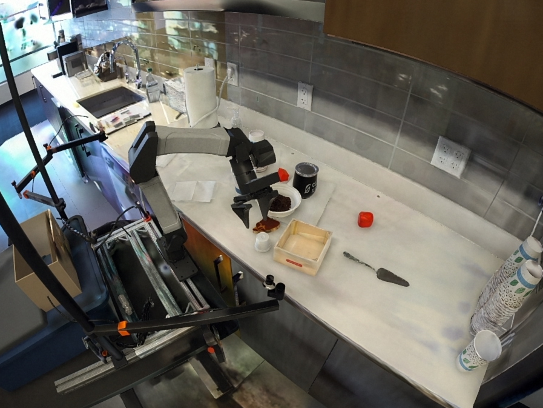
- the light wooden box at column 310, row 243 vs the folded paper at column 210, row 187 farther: the folded paper
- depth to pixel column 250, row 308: 62.9 cm
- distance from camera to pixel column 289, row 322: 93.6 cm
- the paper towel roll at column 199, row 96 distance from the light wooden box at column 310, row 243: 82.8 cm
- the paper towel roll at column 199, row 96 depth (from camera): 128.7 cm
